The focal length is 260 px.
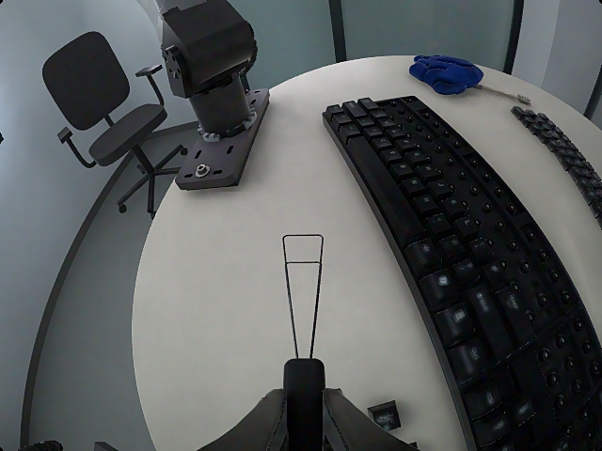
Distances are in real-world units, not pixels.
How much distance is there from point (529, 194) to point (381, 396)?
234 mm

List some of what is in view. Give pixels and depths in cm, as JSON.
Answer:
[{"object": "black keyboard", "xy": [540, 364], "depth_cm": 9.7}, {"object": "beige brush", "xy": [528, 102], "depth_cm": 28.0}, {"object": "blue cloth", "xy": [467, 76], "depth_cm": 28.4}]

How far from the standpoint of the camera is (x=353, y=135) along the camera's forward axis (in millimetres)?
232

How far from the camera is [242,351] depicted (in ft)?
0.507

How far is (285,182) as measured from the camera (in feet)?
0.795

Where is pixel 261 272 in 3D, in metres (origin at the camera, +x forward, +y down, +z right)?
(0.189, 0.035, -0.030)

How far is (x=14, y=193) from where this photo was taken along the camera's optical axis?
808 mm

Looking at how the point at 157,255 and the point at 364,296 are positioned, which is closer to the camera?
the point at 364,296

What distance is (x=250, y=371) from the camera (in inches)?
5.74

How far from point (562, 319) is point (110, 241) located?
181.1cm

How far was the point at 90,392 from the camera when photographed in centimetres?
74.4

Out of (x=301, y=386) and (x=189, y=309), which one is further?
(x=189, y=309)

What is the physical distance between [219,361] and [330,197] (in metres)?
0.158

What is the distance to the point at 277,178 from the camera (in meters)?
0.248

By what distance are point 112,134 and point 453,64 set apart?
1561mm

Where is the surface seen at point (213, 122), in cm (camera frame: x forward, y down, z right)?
(25.5, -11.2, -9.6)

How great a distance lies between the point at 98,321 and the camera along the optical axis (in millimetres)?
972

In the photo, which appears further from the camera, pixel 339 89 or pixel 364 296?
pixel 339 89
